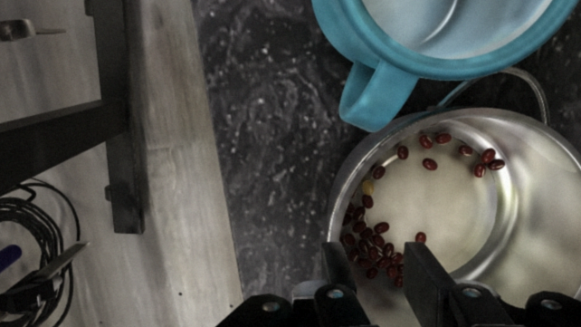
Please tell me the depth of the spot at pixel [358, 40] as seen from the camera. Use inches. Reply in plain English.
Measured from the camera, the spot at pixel [358, 40] is 5.6 in away.
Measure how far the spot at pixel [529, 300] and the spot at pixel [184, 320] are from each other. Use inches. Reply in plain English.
The segment joining the spot at pixel [529, 300] and the spot at pixel [184, 320] has a length of 48.8 in.
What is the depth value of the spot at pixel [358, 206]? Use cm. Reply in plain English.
From where the picture was taken, the spot at pixel [358, 206] is about 23.4 cm away.
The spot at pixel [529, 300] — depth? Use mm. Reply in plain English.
The camera is separated from the spot at pixel [529, 300] by 118 mm.
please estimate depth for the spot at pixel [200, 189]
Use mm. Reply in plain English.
From where the picture was taken, the spot at pixel [200, 189] is about 1132 mm away.
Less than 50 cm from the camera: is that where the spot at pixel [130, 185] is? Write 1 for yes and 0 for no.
0
